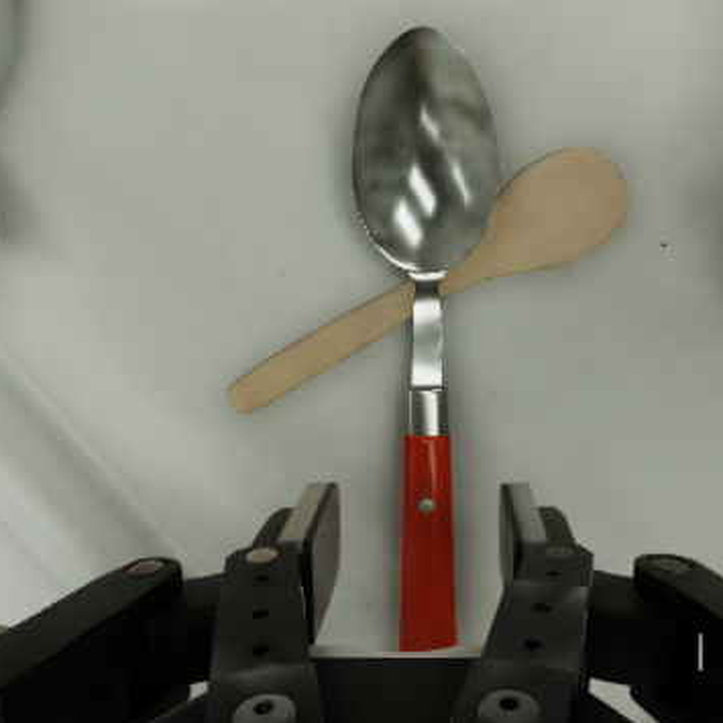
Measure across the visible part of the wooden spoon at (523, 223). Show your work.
Actual span ≈ 2.5 cm
Opposite edges: (505, 186), (546, 268)
Span in pixels = √((546 - 505)² + (268 - 186)²) = 92 px
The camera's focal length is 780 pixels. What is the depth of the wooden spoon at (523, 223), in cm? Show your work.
Depth = focal length · actual span / span in pixels = 780 · 2.5 / 92 = 21.2 cm
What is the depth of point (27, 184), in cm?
22.0
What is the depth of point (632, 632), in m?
0.128
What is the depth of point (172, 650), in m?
0.128
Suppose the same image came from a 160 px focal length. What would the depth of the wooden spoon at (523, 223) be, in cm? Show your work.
Depth = focal length · actual span / span in pixels = 160 · 2.5 / 92 = 4.3 cm
